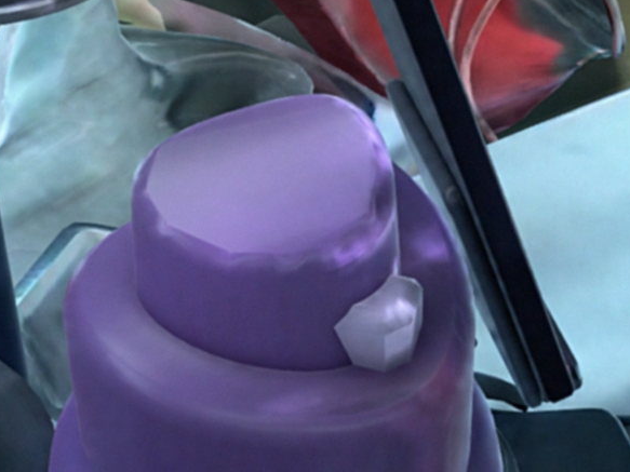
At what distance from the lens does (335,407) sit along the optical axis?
1.079ft

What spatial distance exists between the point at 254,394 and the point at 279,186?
0.119 ft

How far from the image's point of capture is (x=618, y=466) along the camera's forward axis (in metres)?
0.660

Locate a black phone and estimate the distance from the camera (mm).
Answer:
(415, 5), 462 mm

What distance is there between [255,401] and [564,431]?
360 mm

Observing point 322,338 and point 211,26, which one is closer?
point 322,338

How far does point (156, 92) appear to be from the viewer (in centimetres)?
79.5

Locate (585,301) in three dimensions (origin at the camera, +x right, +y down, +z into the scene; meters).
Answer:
(0.104, 0.025, 0.745)

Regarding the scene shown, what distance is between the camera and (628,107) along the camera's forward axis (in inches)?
33.10

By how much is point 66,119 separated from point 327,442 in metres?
0.465

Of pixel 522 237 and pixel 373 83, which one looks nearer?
pixel 522 237

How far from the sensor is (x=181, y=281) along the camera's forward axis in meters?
0.333

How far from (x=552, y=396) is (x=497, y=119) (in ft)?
1.205

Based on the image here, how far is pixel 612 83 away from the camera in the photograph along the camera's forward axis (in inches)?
61.52

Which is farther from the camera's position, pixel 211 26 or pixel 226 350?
pixel 211 26

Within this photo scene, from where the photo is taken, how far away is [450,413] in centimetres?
33.9

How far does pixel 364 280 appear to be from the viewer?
330 millimetres

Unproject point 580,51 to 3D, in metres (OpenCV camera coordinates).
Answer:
(0.128, -0.089, 0.931)
